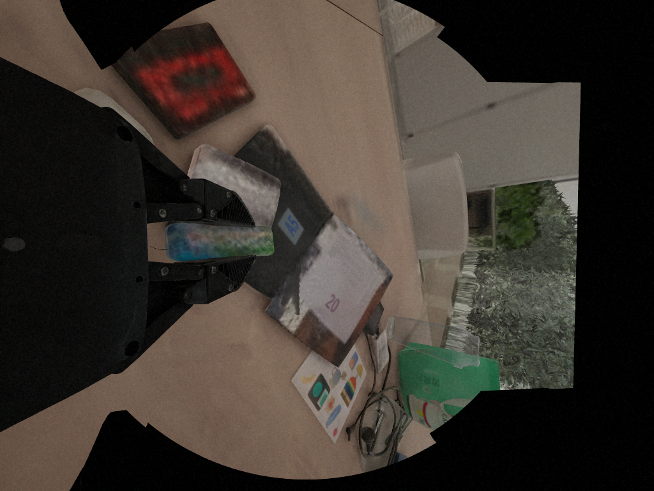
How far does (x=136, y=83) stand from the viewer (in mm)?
176

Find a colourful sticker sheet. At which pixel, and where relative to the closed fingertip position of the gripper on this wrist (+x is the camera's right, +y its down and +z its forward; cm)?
[319, 384], offset (6.5, 25.9, 17.9)

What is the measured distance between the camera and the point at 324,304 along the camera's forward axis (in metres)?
0.363

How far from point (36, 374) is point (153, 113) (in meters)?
0.238

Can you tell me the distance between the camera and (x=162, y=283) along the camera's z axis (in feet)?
0.334

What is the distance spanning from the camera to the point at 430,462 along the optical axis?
0.47 inches

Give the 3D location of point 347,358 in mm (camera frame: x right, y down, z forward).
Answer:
(45, 246, 440)

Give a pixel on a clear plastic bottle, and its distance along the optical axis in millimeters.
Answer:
(415, 338), 531 millimeters

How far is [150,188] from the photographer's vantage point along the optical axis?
0.096 metres

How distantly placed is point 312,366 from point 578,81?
16.30 inches

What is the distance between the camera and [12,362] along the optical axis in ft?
0.134

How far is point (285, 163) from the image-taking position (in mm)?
302

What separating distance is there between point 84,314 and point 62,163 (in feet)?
0.124

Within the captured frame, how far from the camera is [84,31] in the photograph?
10 millimetres

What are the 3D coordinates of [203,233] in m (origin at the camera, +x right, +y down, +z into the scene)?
(-0.097, -0.009, 0.159)

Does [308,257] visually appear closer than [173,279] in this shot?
No

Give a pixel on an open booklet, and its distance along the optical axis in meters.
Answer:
(342, 270), 0.393 meters

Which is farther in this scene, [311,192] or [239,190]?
[311,192]

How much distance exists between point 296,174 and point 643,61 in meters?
0.332
